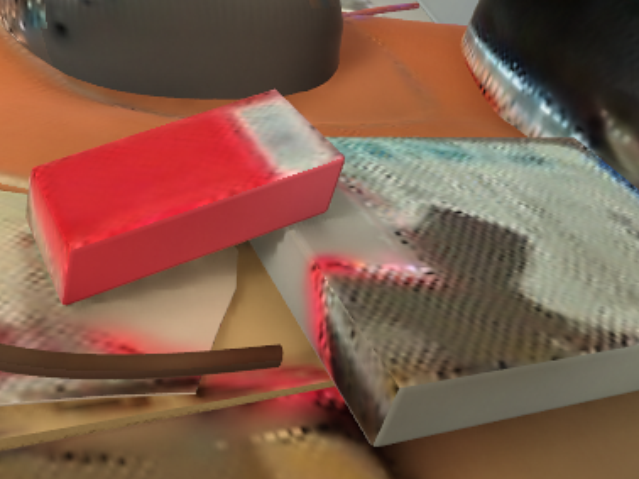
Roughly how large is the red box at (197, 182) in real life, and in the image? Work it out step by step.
Real size ≈ 4.7 cm
Edge pixels: (35, 241), (326, 137)
Size in pixels = √((326 - 35)² + (241 - 137)²) = 309 px
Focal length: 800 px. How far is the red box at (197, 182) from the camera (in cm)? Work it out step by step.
Distance from the camera = focal length × real size / size in pixels = 800 × 4.7 / 309 = 12.2 cm
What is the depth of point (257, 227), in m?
0.12
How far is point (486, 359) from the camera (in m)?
0.10
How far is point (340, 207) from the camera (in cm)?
13.2
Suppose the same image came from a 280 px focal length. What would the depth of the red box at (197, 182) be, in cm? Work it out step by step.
Distance from the camera = focal length × real size / size in pixels = 280 × 4.7 / 309 = 4.3 cm
